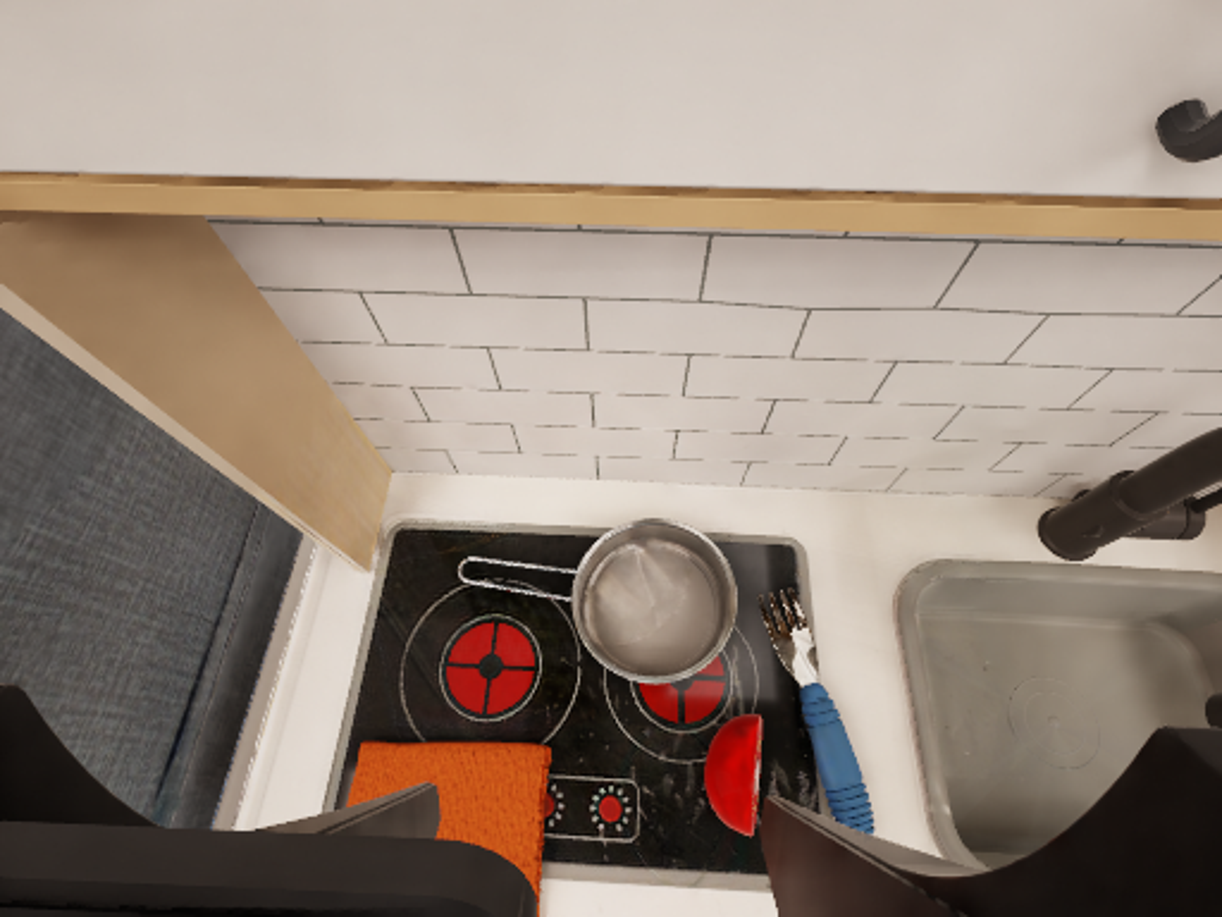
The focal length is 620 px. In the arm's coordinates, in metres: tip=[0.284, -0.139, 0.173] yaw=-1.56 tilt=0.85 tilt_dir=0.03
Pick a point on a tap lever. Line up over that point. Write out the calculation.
Tap lever: at (1199, 507)
Spot straight below the gripper: (612, 787)
Error right in the picture ≈ 0.333 m
Error up in the picture ≈ 0.156 m
Picture right, in the arm's axes = (cos(yaw), sin(yaw)) = (cos(-1.56), sin(-1.56)) = (0.011, -1.000)
Picture up, in the arm's axes = (-sin(yaw), cos(yaw)) = (1.000, 0.011)
Move = error right × picture right + error up × picture up = 0.333 × (0.011, -1.000) + 0.156 × (1.000, 0.011) = (0.160, -0.331) m
Goal = tip + move = (0.284, -0.139) + (0.160, -0.331) = (0.444, -0.470) m
Distance to move = √(0.160² + (-0.331)²) = 0.368 m
Lined up to begin with (within 0.02 m)? 0.368 ≥ 0.02, so no
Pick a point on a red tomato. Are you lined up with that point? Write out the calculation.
Red tomato: at (743, 762)
Spot straight below the gripper: (612, 787)
Error right in the picture ≈ 0.064 m
Error up in the picture ≈ 0.013 m
Picture right, in the arm's axes = (cos(yaw), sin(yaw)) = (cos(-1.56), sin(-1.56)) = (0.011, -1.000)
Picture up, in the arm's axes = (-sin(yaw), cos(yaw)) = (1.000, 0.011)
Move = error right × picture right + error up × picture up = 0.064 × (0.011, -1.000) + 0.013 × (1.000, 0.011) = (0.014, -0.064) m
Goal = tip + move = (0.284, -0.139) + (0.014, -0.064) = (0.298, -0.203) m
Distance to move = √(0.014² + (-0.064)²) = 0.066 m
Lined up (within 0.02 m)? 0.066 ≥ 0.02, so no
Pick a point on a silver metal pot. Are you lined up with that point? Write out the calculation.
Silver metal pot: at (674, 626)
Spot straight below the gripper: (612, 787)
Error right in the picture ≈ 0.035 m
Error up in the picture ≈ 0.089 m
Picture right, in the arm's axes = (cos(yaw), sin(yaw)) = (cos(-1.56), sin(-1.56)) = (0.011, -1.000)
Picture up, in the arm's axes = (-sin(yaw), cos(yaw)) = (1.000, 0.011)
Move = error right × picture right + error up × picture up = 0.035 × (0.011, -1.000) + 0.089 × (1.000, 0.011) = (0.089, -0.034) m
Goal = tip + move = (0.284, -0.139) + (0.089, -0.034) = (0.373, -0.173) m
Distance to move = √(0.089² + (-0.034)²) = 0.095 m
Lined up (within 0.02 m)? 0.095 ≥ 0.02, so no
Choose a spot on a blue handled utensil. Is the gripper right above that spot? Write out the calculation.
Blue handled utensil: at (848, 808)
Spot straight below the gripper: (612, 787)
Error right in the picture ≈ 0.126 m
Error up in the picture ≈ -0.005 m
Picture right, in the arm's axes = (cos(yaw), sin(yaw)) = (cos(-1.56), sin(-1.56)) = (0.011, -1.000)
Picture up, in the arm's axes = (-sin(yaw), cos(yaw)) = (1.000, 0.011)
Move = error right × picture right + error up × picture up = 0.126 × (0.011, -1.000) + (-0.005) × (1.000, 0.011) = (-0.004, -0.126) m
Goal = tip + move = (0.284, -0.139) + (-0.004, -0.126) = (0.280, -0.265) m
Distance to move = √((-0.004)² + (-0.126)²) = 0.126 m
Lined up (within 0.02 m)? 0.126 ≥ 0.02, so no
